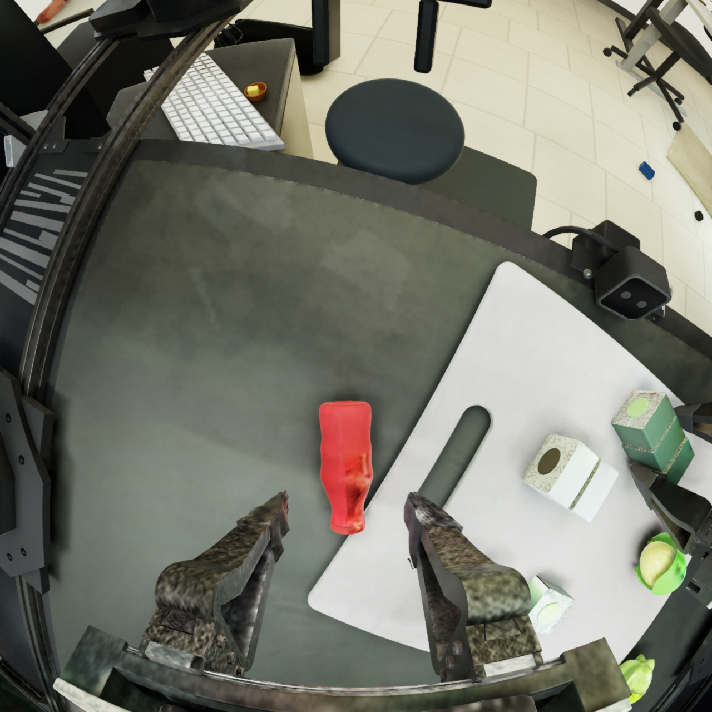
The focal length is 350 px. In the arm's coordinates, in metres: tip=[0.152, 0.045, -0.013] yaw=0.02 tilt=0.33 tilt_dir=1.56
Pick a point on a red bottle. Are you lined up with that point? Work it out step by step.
Red bottle: pixel (344, 420)
Going straight down, the gripper lands at: (347, 485)
Error right in the picture ≈ -0.001 m
Error up in the picture ≈ 0.036 m
Picture right, in the arm's axes = (cos(yaw), sin(yaw)) = (cos(0.02), sin(0.02)) = (1.000, 0.020)
Picture up, in the arm's axes = (-sin(yaw), cos(yaw)) = (-0.020, 1.000)
Move = error right × picture right + error up × picture up = -0.001 × (1.000, 0.020) + 0.036 × (-0.020, 1.000) = (-0.002, 0.036) m
Target = tip + move = (0.152, 0.045) + (-0.002, 0.036) = (0.150, 0.081) m
Distance to move = √((-0.002)² + 0.036²) = 0.036 m
Lined up (within 0.02 m)? 0.036 ≥ 0.02, so no
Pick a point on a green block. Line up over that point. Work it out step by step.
Green block: pixel (640, 418)
Going straight down, the gripper lands at: (347, 485)
Error right in the picture ≈ 0.196 m
Error up in the picture ≈ 0.027 m
Picture right, in the arm's axes = (cos(yaw), sin(yaw)) = (cos(0.02), sin(0.02)) = (1.000, 0.020)
Picture up, in the arm's axes = (-sin(yaw), cos(yaw)) = (-0.020, 1.000)
Move = error right × picture right + error up × picture up = 0.196 × (1.000, 0.020) + 0.027 × (-0.020, 1.000) = (0.195, 0.031) m
Target = tip + move = (0.152, 0.045) + (0.195, 0.031) = (0.347, 0.076) m
Distance to move = √(0.195² + 0.031²) = 0.197 m
Lined up to begin with (within 0.02 m)? 0.197 ≥ 0.02, so no
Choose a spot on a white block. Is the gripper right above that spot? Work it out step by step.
White block: pixel (574, 464)
Going straight down, the gripper lands at: (347, 485)
Error right in the picture ≈ 0.130 m
Error up in the picture ≈ 0.005 m
Picture right, in the arm's axes = (cos(yaw), sin(yaw)) = (cos(0.02), sin(0.02)) = (1.000, 0.020)
Picture up, in the arm's axes = (-sin(yaw), cos(yaw)) = (-0.020, 1.000)
Move = error right × picture right + error up × picture up = 0.130 × (1.000, 0.020) + 0.005 × (-0.020, 1.000) = (0.130, 0.008) m
Target = tip + move = (0.152, 0.045) + (0.130, 0.008) = (0.282, 0.053) m
Distance to move = √(0.130² + 0.008²) = 0.130 m
Lined up (within 0.02 m)? 0.130 ≥ 0.02, so no
